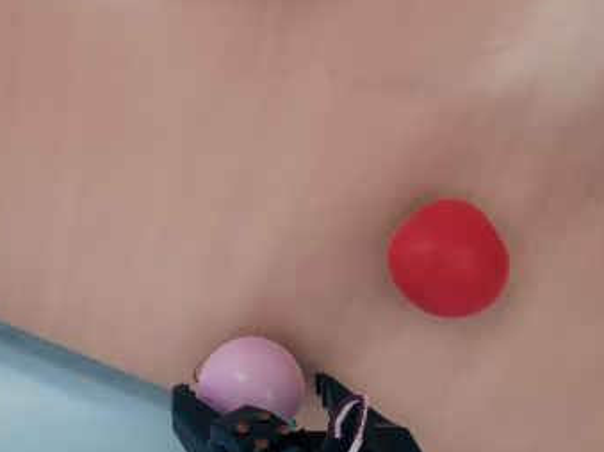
Would the red tomato make it through a 10 centimetres-wide passage?
=> yes
